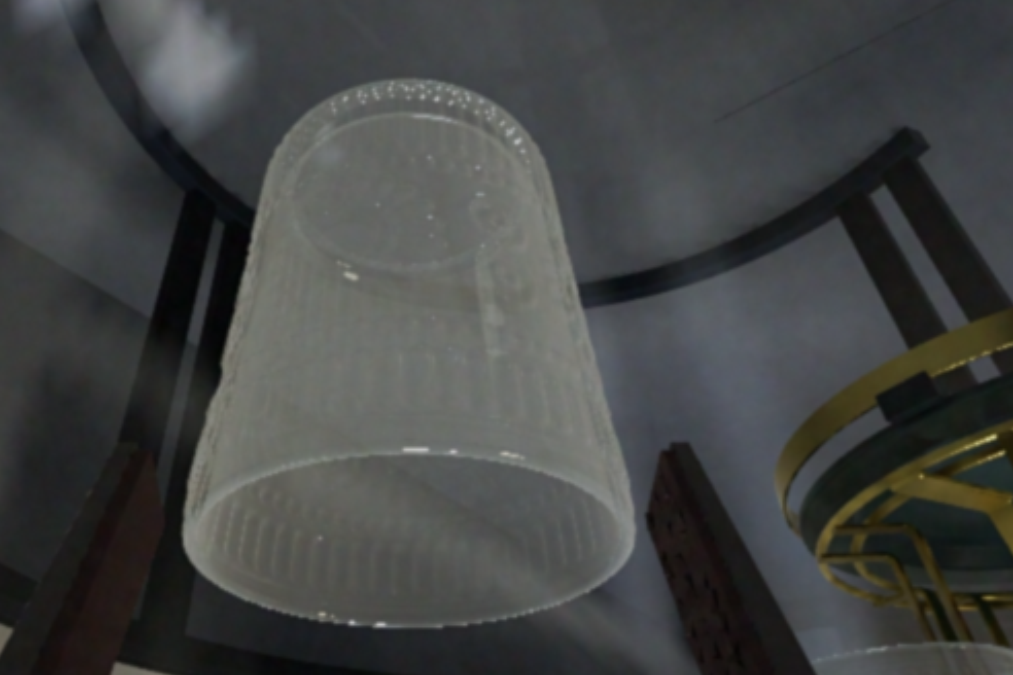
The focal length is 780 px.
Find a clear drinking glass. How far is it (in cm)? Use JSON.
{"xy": [367, 387], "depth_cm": 11.5}
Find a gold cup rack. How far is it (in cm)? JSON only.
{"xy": [861, 517], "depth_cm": 31.6}
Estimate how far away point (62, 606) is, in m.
0.115
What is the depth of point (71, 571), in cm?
11.9
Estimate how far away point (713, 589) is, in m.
0.119
